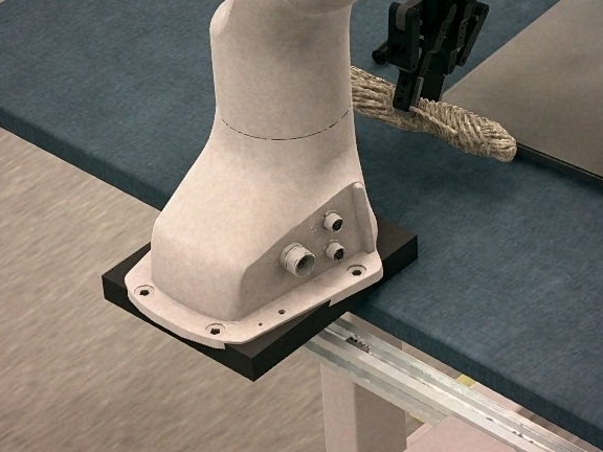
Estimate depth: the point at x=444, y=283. roughly 2.39 m
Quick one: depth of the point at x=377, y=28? roughly 2.69 m
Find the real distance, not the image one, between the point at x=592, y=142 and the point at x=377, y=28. roughly 0.28 m
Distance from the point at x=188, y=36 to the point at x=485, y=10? roughly 0.32 m
